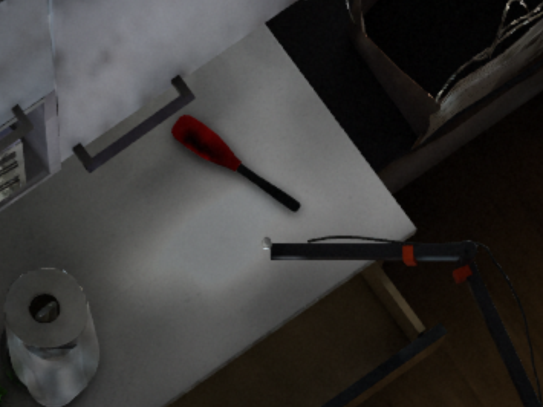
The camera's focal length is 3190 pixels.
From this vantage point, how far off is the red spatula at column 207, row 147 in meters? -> 4.69
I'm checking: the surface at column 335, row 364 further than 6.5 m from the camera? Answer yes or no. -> No.
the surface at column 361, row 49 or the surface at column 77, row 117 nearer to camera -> surface at column 77, row 117
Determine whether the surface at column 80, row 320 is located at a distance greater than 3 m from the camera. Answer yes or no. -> Yes.
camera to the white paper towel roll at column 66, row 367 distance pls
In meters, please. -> 4.41
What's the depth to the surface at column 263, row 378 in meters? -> 4.81
